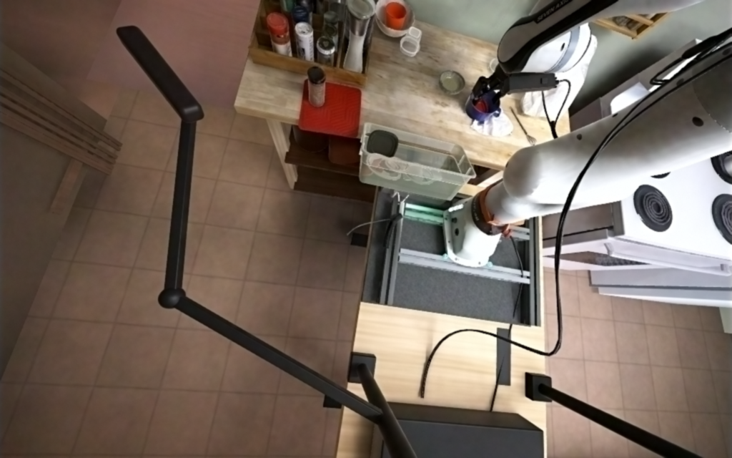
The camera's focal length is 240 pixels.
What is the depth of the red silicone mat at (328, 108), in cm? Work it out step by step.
True size ≈ 18.6 cm
Edge pixels: (301, 104), (360, 113)
Size in pixels = sqrt((360 - 301)^2 + (113 - 104)^2) = 60 px
Distance = focal length * true size / size in pixels = 240 * 18.6 / 60 = 74.4 cm
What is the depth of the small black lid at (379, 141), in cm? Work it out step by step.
True size ≈ 10.1 cm
Edge pixels: (368, 139), (398, 146)
Size in pixels = sqrt((398 - 368)^2 + (146 - 139)^2) = 31 px
Distance = focal length * true size / size in pixels = 240 * 10.1 / 31 = 78.2 cm
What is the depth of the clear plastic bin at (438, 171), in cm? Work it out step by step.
True size ≈ 34.8 cm
Edge pixels: (359, 151), (475, 175)
Size in pixels = sqrt((475 - 359)^2 + (175 - 151)^2) = 118 px
Distance = focal length * true size / size in pixels = 240 * 34.8 / 118 = 70.8 cm
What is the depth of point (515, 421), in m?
0.67
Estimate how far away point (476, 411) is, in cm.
68.4
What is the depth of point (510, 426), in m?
0.63
